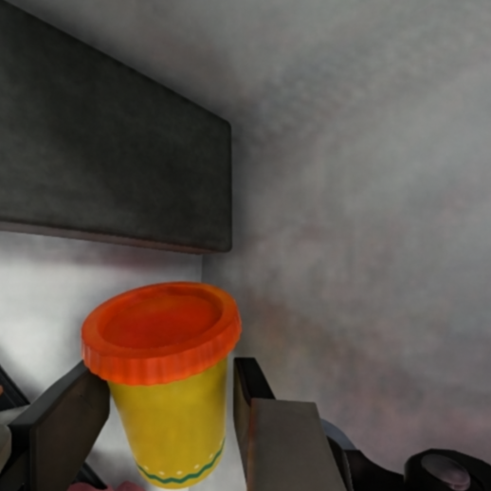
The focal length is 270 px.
Q: in the end effector's frame, how should the end effector translate to align with the surface at [96, 470]?
31 millimeters to the left, then 40 millimeters down.
I'd like the distance from the camera to the surface at [96, 470].
103 millimeters.
how far in front of the tool tip is the surface at [144, 308], along the approach
8 millimeters.
Does the ray from the fingers go within 40 millimeters of the surface at [144, 308]? True or false?
True.
